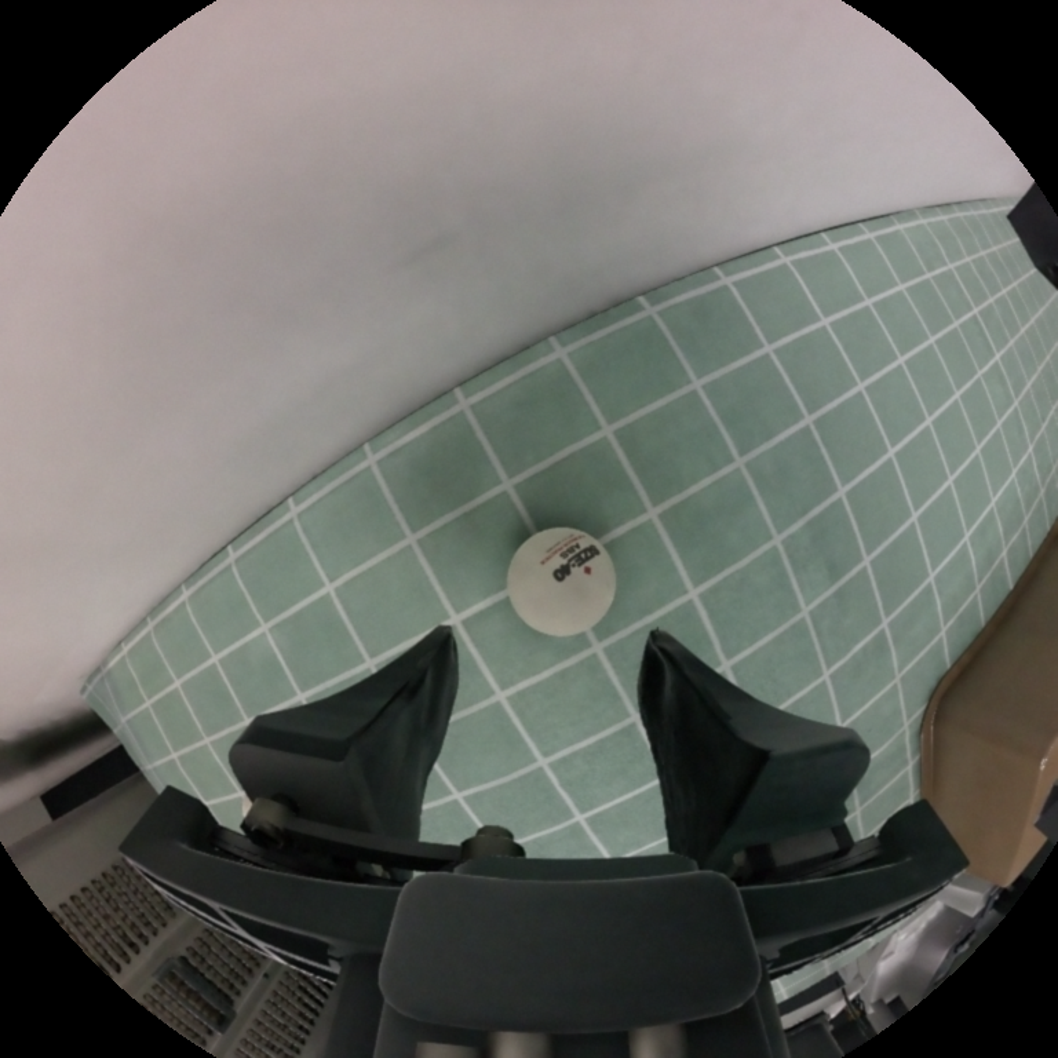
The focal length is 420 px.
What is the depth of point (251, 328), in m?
0.079
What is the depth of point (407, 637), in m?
0.180
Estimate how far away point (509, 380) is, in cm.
17.5
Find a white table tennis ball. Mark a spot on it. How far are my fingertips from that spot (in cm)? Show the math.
Where the fingertips would meet: at (555, 653), depth ≈ 11.7 cm
White table tennis ball: at (573, 587), depth ≈ 13.6 cm
Forward = object depth - fingertip depth = 13.6 - 11.7 = 1.9 cm
Right of the fingertips ≈ 0.7 cm
Down from the fingertips ≈ -1.7 cm
Total distance = √(forward² + right² + down²) = √(1.9² + 0.7² + (-1.7)²) = 2.6 cm
